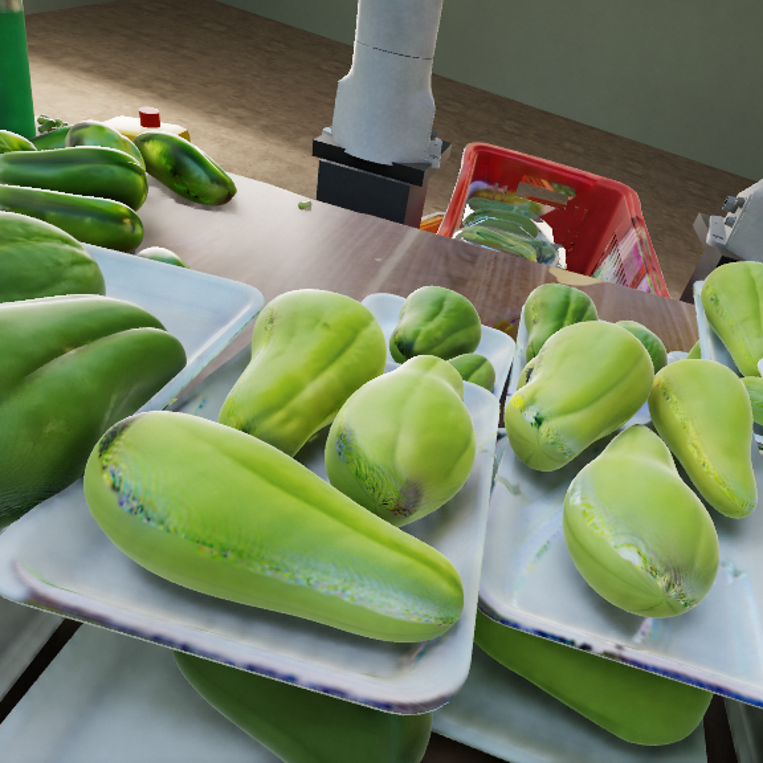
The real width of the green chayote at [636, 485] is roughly 5.5 centimetres.
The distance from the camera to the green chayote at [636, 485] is 21.8 centimetres.
